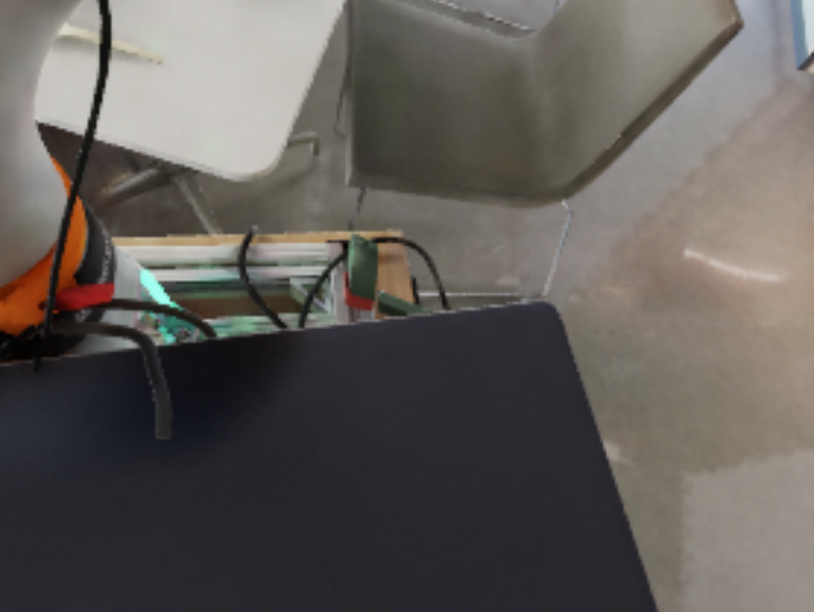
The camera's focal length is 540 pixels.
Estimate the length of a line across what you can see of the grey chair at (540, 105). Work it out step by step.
Actual span ≈ 66.9 cm
Opposite edges: (346, 181), (743, 27)
Span in pixels = sqrt((743 - 346)^2 + (181 - 27)^2) = 426 px
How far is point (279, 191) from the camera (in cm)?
143.7
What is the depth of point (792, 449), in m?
1.535
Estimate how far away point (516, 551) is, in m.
0.327
